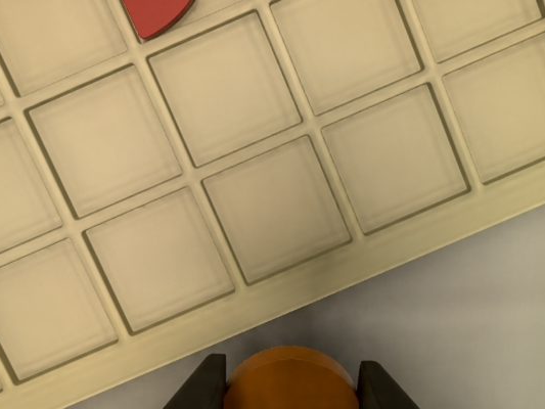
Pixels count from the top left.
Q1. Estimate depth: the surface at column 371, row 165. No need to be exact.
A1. About 14 centimetres.

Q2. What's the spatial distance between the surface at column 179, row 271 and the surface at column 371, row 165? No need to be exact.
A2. They're about 5 centimetres apart.

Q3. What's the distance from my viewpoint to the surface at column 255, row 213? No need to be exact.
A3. Estimated at 15 centimetres.

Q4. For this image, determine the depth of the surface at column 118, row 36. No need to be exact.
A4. 14 centimetres, roughly.

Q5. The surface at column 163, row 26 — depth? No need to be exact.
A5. Roughly 14 centimetres.

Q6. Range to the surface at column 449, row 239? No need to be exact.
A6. Its depth is about 14 centimetres.

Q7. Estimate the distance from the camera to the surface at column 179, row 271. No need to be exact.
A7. 15 centimetres.

